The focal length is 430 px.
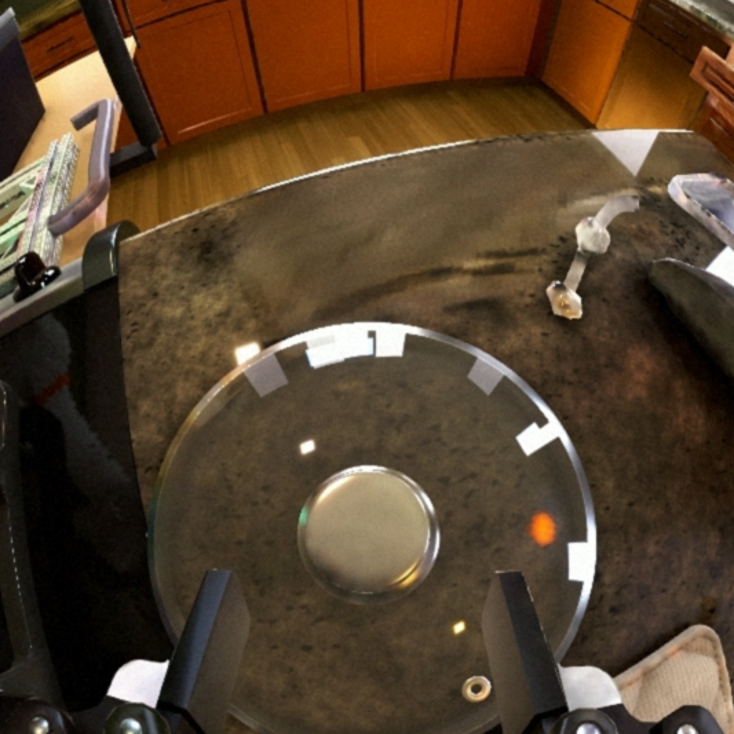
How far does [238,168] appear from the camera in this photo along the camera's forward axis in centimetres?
163.9

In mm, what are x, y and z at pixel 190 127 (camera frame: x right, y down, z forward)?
(-755, -1041, 1548)

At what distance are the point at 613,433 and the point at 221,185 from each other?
1769 millimetres

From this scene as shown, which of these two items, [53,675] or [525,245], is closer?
[53,675]

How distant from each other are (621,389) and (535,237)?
0.340 feet

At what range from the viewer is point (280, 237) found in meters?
0.240

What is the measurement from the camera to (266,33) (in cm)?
129.9

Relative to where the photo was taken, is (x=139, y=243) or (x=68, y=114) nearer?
(x=139, y=243)

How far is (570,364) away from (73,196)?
57.5 centimetres

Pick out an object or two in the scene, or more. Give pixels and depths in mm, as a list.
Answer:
- translucent whitish strip (594,233): 208 mm

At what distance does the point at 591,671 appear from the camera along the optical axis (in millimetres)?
59

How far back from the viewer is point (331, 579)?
0.376ft

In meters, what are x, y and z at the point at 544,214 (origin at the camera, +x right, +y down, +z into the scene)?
(0.113, -0.099, 0.247)

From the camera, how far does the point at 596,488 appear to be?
17.3cm

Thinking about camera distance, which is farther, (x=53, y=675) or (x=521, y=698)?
(x=53, y=675)

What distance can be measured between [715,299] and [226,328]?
10.97 inches

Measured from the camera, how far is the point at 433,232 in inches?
9.42

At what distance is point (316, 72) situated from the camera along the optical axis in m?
1.535
